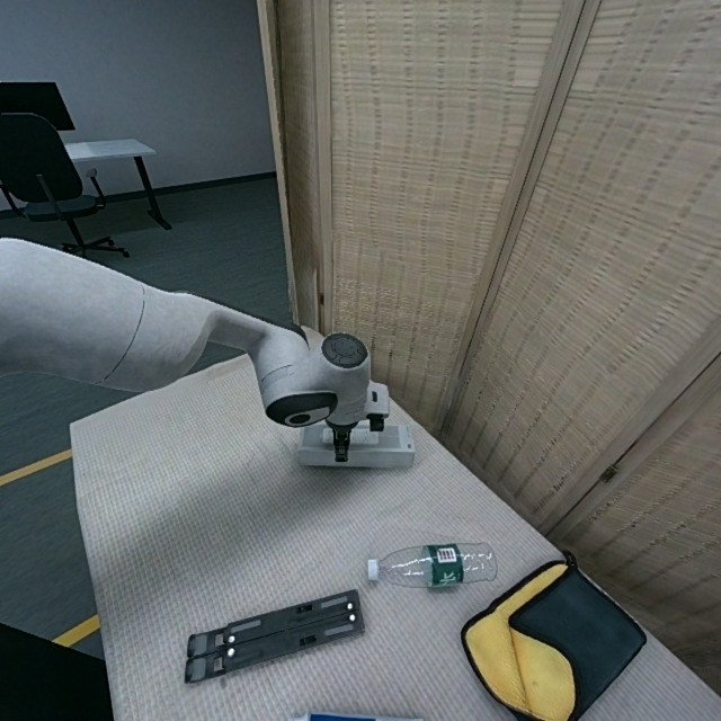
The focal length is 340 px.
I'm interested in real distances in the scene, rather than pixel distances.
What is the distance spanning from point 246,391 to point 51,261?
0.708m

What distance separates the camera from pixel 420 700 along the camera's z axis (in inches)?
19.74

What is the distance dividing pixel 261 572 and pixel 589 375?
0.733m

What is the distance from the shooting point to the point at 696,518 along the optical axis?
0.660 metres

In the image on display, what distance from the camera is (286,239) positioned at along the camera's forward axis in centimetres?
101.3

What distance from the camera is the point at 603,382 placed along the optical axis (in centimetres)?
65.0

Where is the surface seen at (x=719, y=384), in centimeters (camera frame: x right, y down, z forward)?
(52.8, 3.6, 49.8)

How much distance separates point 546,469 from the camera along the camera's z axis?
0.826 meters

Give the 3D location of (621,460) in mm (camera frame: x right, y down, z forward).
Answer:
(493, 189, 641)

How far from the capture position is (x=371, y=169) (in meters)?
0.838

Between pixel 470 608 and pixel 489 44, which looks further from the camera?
pixel 489 44

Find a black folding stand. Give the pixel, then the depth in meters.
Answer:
[252, 640], 0.533 meters

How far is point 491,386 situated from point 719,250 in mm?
580

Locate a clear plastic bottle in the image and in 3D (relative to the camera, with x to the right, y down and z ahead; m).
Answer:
(428, 562), at (0.118, 0.349, 0.585)

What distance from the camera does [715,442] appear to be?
55.4cm

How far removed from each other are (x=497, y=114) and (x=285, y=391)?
0.708m

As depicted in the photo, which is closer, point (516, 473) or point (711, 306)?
point (711, 306)

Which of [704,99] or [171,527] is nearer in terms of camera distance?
[704,99]

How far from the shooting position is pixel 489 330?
37.65 inches
